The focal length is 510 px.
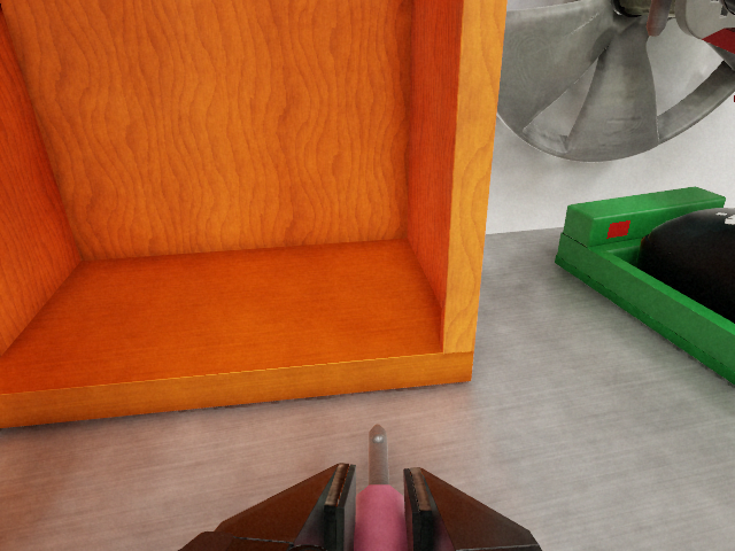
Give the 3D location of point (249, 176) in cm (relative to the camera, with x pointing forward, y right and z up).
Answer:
(28.4, -6.5, 5.5)

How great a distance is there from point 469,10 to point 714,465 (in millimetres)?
173

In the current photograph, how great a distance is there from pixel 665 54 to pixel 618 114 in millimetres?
121

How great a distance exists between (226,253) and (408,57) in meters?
0.147

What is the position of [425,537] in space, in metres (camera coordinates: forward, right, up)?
(0.112, 0.013, -0.057)

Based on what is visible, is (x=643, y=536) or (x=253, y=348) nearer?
(x=643, y=536)

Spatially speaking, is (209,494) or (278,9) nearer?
(209,494)

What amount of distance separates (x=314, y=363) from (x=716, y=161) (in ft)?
1.993

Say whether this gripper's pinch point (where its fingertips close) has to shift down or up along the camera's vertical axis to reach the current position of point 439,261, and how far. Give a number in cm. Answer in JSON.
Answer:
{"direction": "up", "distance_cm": 6.7}

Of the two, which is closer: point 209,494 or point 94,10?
point 209,494

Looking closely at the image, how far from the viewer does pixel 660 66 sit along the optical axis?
0.531 metres

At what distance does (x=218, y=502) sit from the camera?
16.9cm

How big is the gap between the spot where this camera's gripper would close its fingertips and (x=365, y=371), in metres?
0.082

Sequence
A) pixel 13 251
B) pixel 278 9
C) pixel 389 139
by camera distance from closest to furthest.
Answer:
pixel 13 251
pixel 278 9
pixel 389 139

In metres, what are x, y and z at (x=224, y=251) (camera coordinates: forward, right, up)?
(0.301, -0.084, 0.014)

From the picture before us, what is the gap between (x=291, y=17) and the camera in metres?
0.250

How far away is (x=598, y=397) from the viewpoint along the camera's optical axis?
0.210 meters

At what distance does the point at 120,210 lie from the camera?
11.15 inches

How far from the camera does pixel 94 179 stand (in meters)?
0.274

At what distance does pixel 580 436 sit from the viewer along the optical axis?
19.2 cm

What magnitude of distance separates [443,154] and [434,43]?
0.048 meters

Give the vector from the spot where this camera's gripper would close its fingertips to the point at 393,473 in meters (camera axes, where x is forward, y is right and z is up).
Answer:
(0.048, 0.006, -0.008)

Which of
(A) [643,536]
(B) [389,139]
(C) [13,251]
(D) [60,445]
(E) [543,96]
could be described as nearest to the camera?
(A) [643,536]

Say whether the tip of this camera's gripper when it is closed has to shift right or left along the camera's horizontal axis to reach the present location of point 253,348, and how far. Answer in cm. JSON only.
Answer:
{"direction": "left", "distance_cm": 5.1}

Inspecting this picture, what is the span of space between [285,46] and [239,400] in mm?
172

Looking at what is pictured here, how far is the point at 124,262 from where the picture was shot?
291 millimetres

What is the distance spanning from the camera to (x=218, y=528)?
0.088m
